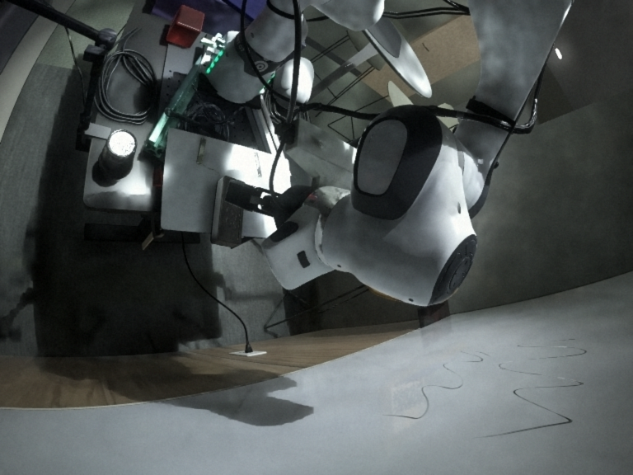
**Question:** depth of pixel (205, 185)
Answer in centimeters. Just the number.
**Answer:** 51.9

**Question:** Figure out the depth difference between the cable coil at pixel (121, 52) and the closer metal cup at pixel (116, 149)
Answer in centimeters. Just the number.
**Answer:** 6.6

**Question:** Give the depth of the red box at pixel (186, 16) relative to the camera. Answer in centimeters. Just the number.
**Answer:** 53.9

